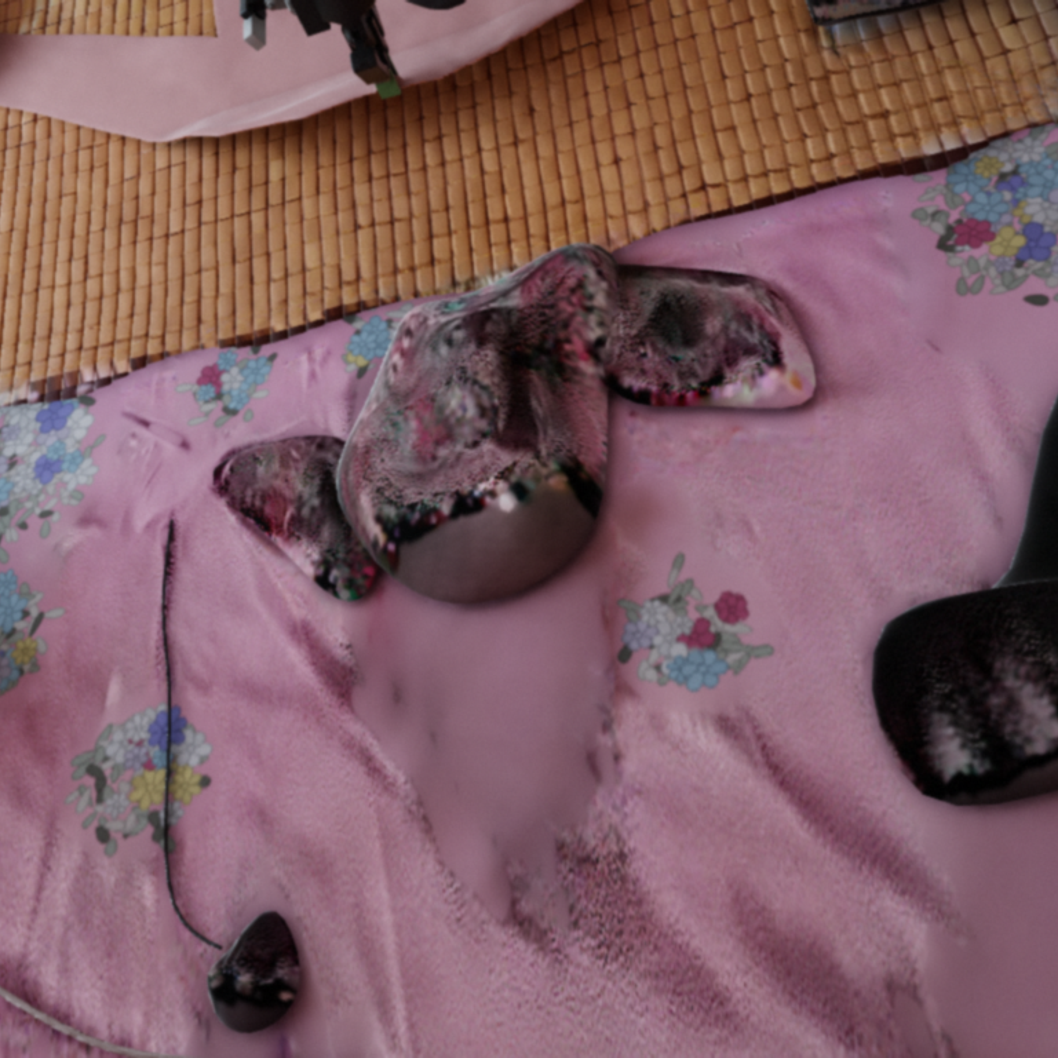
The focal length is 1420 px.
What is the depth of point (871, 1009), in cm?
108.5
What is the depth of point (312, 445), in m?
1.484
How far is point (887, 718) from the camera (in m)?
1.172
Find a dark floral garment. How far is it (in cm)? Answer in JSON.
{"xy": [506, 389], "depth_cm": 136.4}
